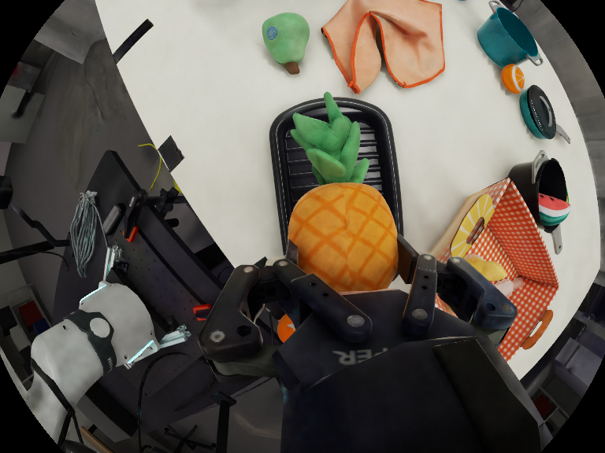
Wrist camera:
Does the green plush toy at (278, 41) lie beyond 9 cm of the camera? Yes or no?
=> yes
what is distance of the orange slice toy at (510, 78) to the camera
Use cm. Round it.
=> In this image, the depth of the orange slice toy at (510, 78) is roughly 22 cm.
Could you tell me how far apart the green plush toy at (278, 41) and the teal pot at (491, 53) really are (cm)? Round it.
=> The direct distance between the green plush toy at (278, 41) and the teal pot at (491, 53) works out to 39 cm.
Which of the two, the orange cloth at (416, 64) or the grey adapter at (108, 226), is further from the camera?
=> Of the orange cloth at (416, 64) and the grey adapter at (108, 226), the more distant from the viewpoint is the grey adapter.
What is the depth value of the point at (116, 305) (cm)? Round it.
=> The point at (116, 305) appears at a camera distance of 28 cm.
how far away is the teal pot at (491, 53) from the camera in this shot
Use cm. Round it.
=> The camera is separated from the teal pot at (491, 53) by 23 cm.
